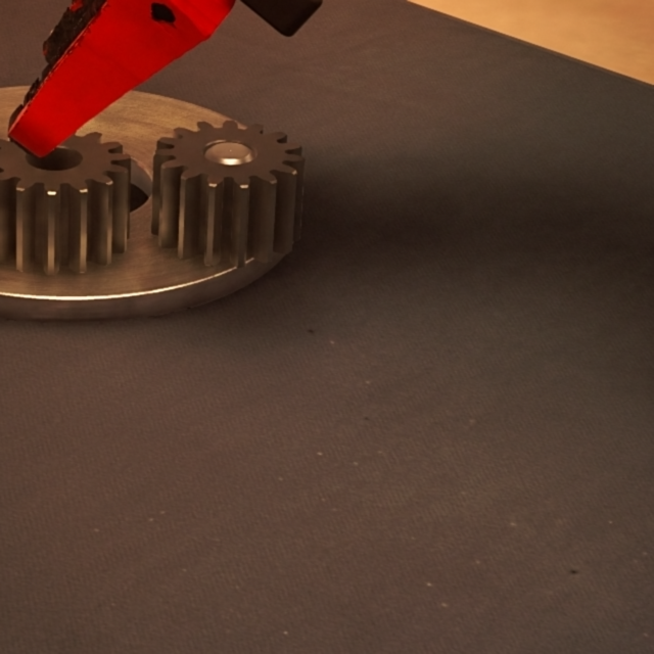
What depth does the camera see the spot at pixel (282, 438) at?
Roughly 67.0 cm from the viewpoint.
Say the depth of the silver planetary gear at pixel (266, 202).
Roughly 72.5 cm from the viewpoint.
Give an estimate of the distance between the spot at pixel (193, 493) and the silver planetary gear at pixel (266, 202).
Best guess: 11.0 cm.
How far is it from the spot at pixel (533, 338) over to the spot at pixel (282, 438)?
My estimate is 8.9 cm.
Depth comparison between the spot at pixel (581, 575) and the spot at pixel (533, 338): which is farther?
It would be the spot at pixel (533, 338).
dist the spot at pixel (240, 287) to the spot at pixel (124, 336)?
It comes to 4.2 cm.
